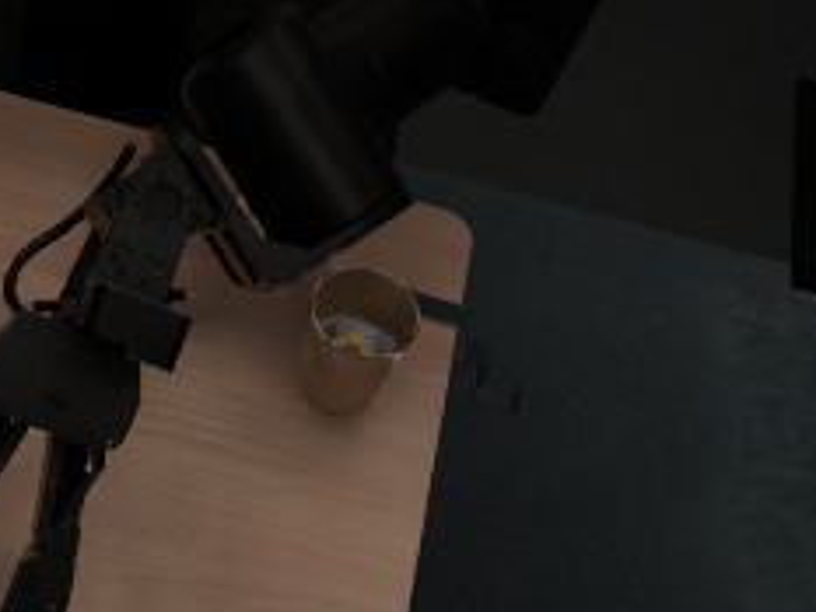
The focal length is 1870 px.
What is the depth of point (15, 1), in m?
1.841
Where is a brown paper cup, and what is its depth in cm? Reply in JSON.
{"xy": [386, 302], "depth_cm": 118.4}
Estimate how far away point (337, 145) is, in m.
0.959
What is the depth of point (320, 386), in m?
1.186
